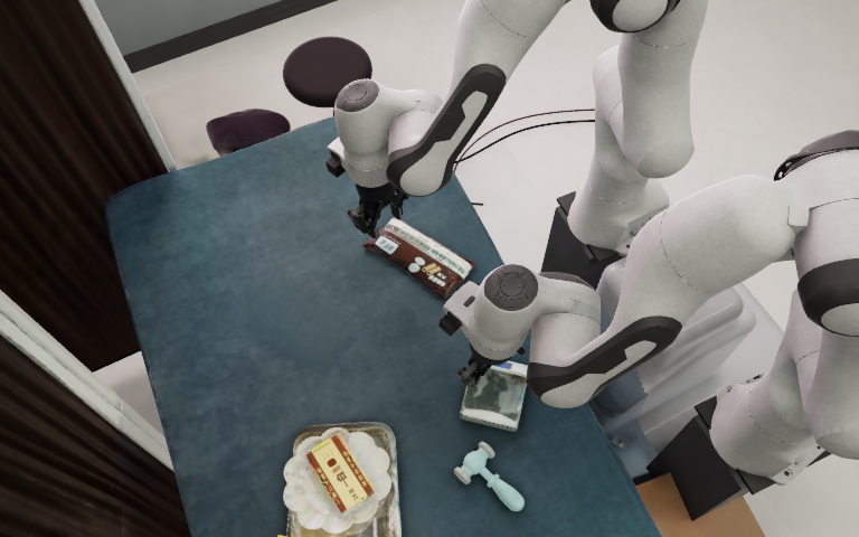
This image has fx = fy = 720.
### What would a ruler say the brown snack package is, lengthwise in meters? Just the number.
0.2

